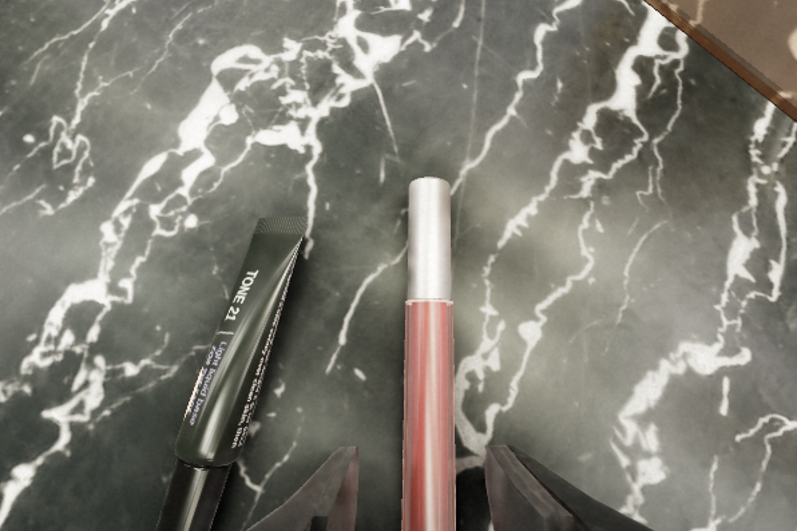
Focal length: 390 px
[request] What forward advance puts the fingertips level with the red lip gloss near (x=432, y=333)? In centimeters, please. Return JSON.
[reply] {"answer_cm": 2.1}
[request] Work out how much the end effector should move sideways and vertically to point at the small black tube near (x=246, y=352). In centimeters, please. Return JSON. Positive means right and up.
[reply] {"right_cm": -5.2, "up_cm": 1.3}
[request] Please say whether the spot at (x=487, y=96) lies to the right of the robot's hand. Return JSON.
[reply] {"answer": true}
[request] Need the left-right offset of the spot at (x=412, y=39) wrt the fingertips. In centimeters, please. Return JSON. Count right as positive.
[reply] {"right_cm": -0.4}
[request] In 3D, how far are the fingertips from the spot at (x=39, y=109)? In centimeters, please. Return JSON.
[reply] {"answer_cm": 18.5}
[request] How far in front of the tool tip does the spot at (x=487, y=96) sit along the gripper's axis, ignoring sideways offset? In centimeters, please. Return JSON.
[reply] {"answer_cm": 9.5}
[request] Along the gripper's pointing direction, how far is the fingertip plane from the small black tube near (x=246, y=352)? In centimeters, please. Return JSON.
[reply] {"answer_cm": 1.6}
